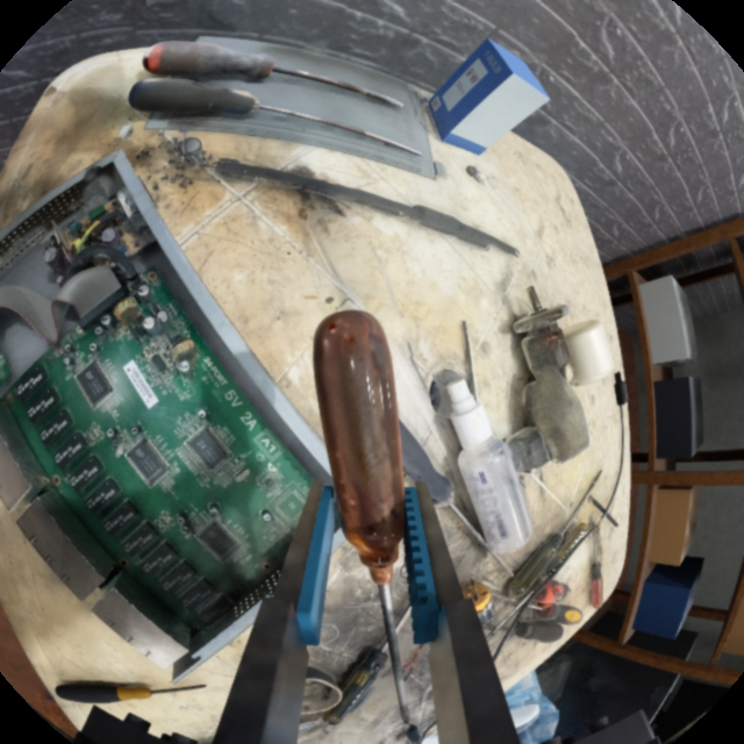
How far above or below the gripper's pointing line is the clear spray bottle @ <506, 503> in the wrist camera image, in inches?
You need 3.7 in down.
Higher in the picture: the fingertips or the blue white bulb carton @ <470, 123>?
In the picture, the blue white bulb carton @ <470, 123> appears higher than the fingertips.
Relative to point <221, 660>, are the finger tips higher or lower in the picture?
In the picture, the finger tips appear higher than point <221, 660>.
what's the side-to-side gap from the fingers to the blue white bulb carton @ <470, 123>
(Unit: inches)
Maybe 4.3 in right.
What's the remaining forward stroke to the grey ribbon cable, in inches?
Approx. 2.5 in.
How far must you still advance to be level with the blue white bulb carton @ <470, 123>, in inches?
Still 10.2 in.
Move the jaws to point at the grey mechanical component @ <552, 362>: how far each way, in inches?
6.7 in right and 0.1 in up to line up with the grey mechanical component.
